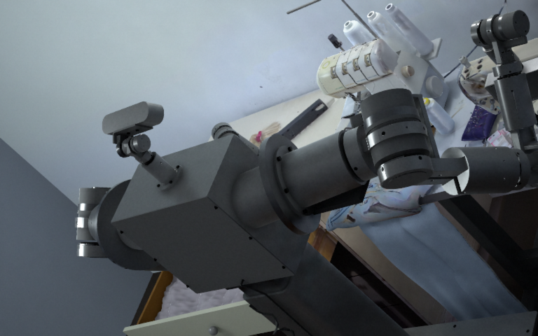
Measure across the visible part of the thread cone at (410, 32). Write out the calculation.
Actual size ≈ 18.0 cm
Edge pixels: (385, 7), (430, 52)
Size in the image = √((430 − 385)² + (52 − 7)²) = 64 px
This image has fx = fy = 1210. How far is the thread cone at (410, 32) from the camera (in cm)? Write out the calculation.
Depth = focal length × actual size / size in the image = 1210 × 18.0 / 64 = 340.3 cm
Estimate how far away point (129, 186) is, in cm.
272.8
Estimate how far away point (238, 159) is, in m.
2.544
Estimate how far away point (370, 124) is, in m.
2.382
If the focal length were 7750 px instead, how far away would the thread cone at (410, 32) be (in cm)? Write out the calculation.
Depth = focal length × actual size / size in the image = 7750 × 18.0 / 64 = 2179.7 cm
